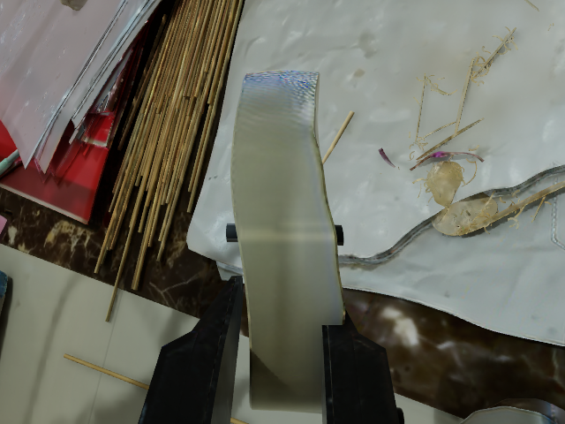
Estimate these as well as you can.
Question: How far from the camera would you say the pale yellow plant scrap at <443, 174> is in centimetres?
Answer: 33 centimetres.

Question: The bamboo stick at <211, 19> and the point at <291, 99>: which is further from the camera?
Answer: The bamboo stick at <211, 19>.

Question: How much distance separates the camera from the point at <47, 271> in centimetres?
Answer: 56 centimetres.

Question: Estimate depth: the point at <228, 371>. Give it in centimetres.
Answer: 12 centimetres.

Question: The bamboo stick at <211, 19> is how far from the point at <354, 271> in centimetres?
Answer: 26 centimetres.

Question: How far are the point at <291, 99> and the pale yellow plant scrap at <443, 174> from each other in centimetres?
Answer: 22 centimetres.

Question: Would you say the point at <68, 130> sits under 120 centimetres away from the camera? (yes/no)
Answer: Yes.

